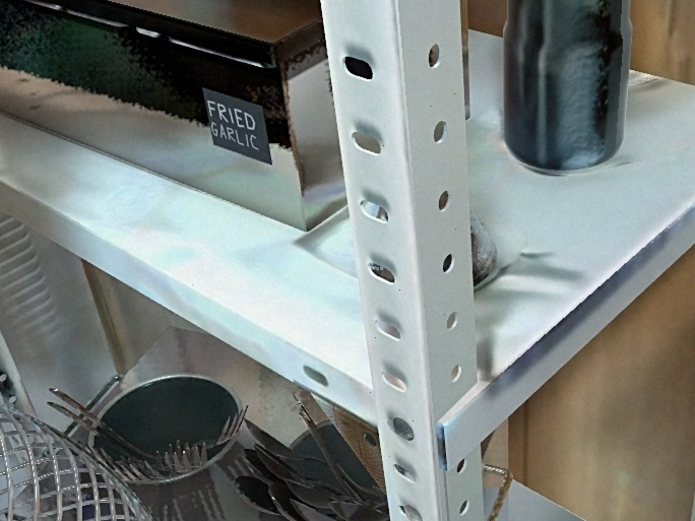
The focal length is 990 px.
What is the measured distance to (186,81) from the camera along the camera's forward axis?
0.480m

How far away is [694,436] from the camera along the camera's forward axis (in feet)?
2.394

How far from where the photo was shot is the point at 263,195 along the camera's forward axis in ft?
1.593

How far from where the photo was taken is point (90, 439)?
0.760 m

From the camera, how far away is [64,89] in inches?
22.07

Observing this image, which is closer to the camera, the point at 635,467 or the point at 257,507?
the point at 257,507

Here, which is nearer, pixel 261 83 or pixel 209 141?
pixel 261 83

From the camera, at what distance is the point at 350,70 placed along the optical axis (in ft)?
1.524

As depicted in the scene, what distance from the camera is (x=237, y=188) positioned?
0.497m

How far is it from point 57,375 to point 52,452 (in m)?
0.778

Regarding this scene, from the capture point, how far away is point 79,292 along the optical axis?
1.063 m

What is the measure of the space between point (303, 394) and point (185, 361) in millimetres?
114

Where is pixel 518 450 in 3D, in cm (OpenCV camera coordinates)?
(15.6, 17.3, 89.2)

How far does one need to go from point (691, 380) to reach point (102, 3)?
477mm

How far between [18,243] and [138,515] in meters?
0.678

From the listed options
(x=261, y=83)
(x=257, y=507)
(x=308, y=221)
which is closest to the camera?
(x=261, y=83)

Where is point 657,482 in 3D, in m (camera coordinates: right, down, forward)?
(0.249, 0.179, 0.782)
